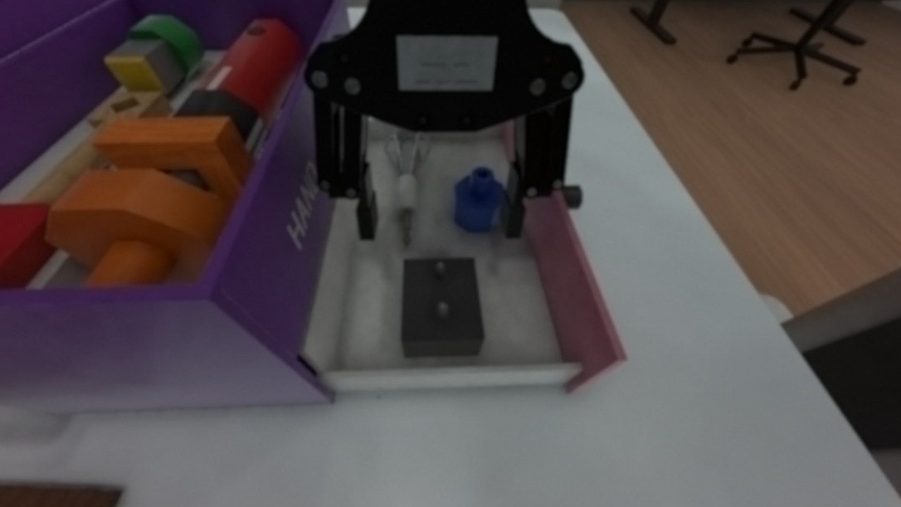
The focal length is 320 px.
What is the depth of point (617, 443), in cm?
15.5
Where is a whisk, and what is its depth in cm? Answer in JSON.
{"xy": [405, 187], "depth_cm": 22.9}
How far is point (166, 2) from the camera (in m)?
0.206
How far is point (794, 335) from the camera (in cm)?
37.2
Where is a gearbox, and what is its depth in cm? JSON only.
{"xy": [474, 215], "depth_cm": 20.8}
